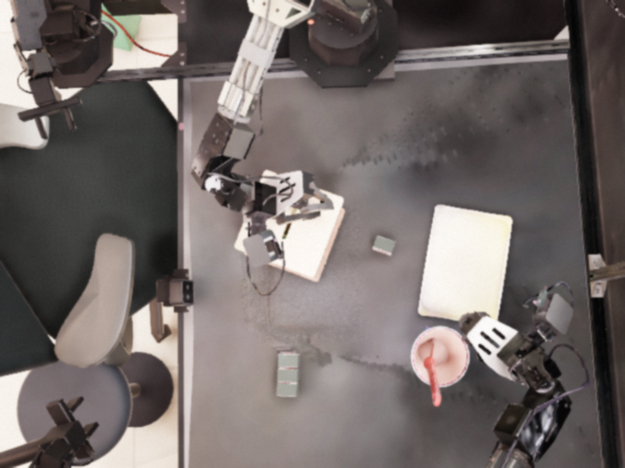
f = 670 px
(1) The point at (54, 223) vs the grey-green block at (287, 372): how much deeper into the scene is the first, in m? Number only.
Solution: 0.34
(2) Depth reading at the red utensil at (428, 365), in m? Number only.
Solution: 1.12
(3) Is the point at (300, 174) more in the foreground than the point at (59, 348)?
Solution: yes
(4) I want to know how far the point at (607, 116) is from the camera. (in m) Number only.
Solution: 1.14
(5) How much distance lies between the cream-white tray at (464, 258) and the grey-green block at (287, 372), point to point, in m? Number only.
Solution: 0.38
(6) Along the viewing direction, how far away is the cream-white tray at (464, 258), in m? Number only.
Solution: 1.23
